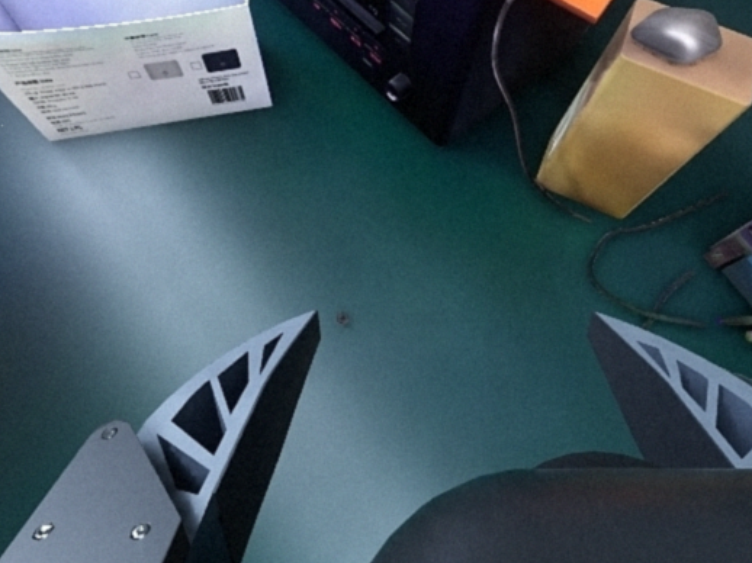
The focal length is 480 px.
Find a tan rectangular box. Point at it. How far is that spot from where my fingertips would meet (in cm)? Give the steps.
Where the fingertips would meet: pixel (453, 339), depth ≈ 15.8 cm
Tan rectangular box: pixel (603, 155), depth ≈ 34.5 cm
Ahead = object depth - fingertip depth = 34.5 - 15.8 = 18.7 cm
Right of the fingertips ≈ 12.4 cm
Down from the fingertips ≈ -9.2 cm
Straight-line distance = √(ahead² + right² + down²) = √(18.7² + 12.4² + (-9.2)²) = 24.3 cm
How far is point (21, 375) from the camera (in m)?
0.303
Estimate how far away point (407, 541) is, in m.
0.022
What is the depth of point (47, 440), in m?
0.290
